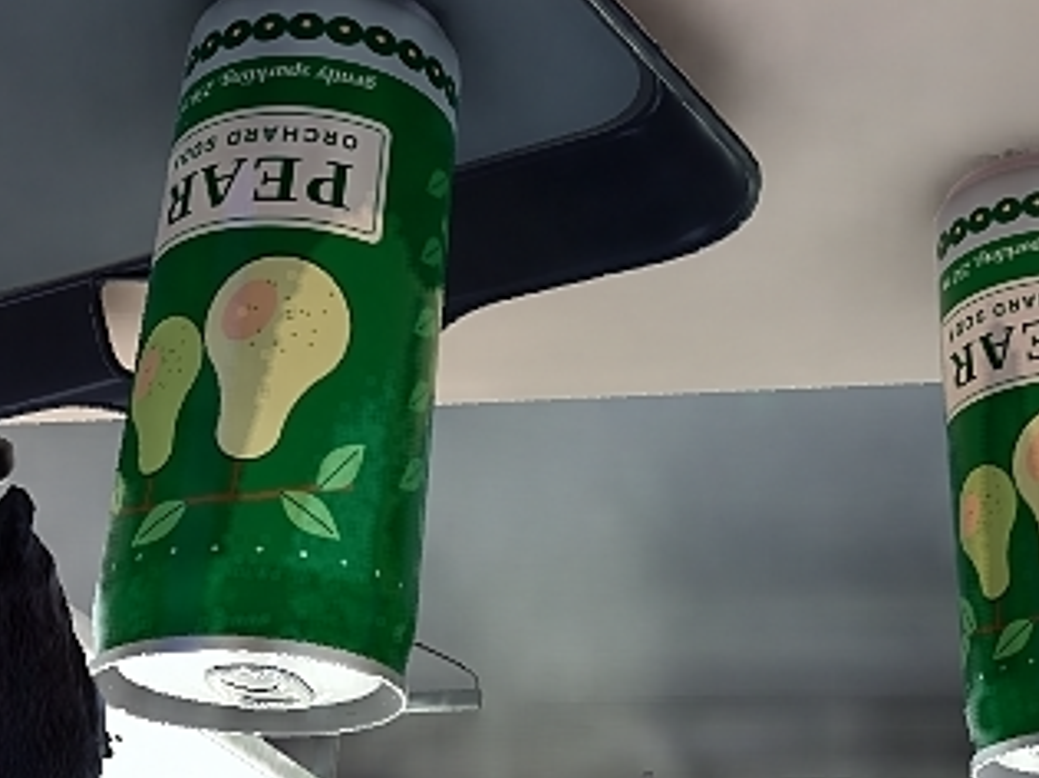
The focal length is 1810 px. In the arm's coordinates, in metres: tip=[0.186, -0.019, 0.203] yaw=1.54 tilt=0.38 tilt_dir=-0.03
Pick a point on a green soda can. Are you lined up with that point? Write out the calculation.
Green soda can: at (222, 562)
Where the gripper would land: above the image
Error right in the image ≈ -0.070 m
Error up in the image ≈ -0.161 m
Image right, in the arm's axes = (cos(yaw), sin(yaw)) = (cos(1.54), sin(1.54)) = (0.031, 1.000)
Image up, in the arm's axes = (-sin(yaw), cos(yaw)) = (-1.000, 0.031)
Move = error right * image right + error up * image up = -0.070 * (0.031, 1.000) + (-0.161) * (-1.000, 0.031) = (0.159, -0.075) m
Goal = tip + move = (0.186, -0.019) + (0.159, -0.075) = (0.345, -0.094) m
Length of the move = sqrt(0.159^2 + (-0.075)^2) = 0.176 m
Lined up (within 0.02 m)? 0.176 >= 0.02, so no
